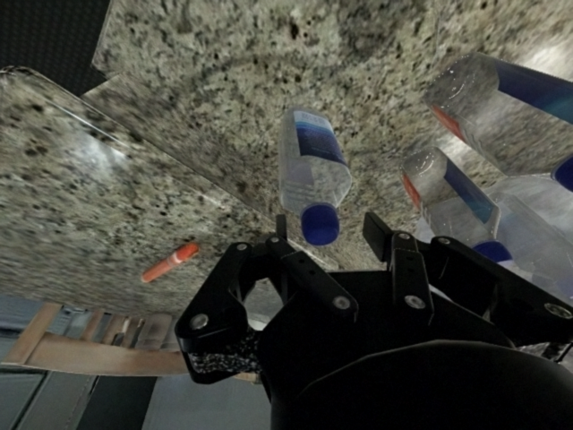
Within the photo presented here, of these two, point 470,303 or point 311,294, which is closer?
point 311,294

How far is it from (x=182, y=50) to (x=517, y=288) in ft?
1.030

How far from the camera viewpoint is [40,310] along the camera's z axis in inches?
18.70

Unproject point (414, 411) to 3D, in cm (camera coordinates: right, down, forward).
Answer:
(1.9, 2.9, 3.1)

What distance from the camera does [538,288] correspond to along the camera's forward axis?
8.1cm

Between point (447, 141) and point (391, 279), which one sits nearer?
point (391, 279)

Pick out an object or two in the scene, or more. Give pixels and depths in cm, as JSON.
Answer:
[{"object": "wooden chair", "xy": [38, 355], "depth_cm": 45.2}, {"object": "orange marker", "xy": [146, 277], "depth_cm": 30.6}, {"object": "empty water bottle", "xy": [535, 117], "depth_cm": 15.1}]

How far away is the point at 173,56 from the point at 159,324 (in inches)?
19.79

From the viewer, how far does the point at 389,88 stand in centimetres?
25.0

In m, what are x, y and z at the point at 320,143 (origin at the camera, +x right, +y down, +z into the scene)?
(0.033, -0.069, 0.200)

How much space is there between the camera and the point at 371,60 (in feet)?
0.749

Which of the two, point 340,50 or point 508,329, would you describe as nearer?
point 508,329

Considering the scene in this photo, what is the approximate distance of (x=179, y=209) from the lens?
22.7 centimetres

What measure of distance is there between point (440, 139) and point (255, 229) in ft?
0.980

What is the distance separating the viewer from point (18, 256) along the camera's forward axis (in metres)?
0.285

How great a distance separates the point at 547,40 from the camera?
221 mm

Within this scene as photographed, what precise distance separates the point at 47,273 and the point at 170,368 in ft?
1.564

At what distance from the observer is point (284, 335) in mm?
68
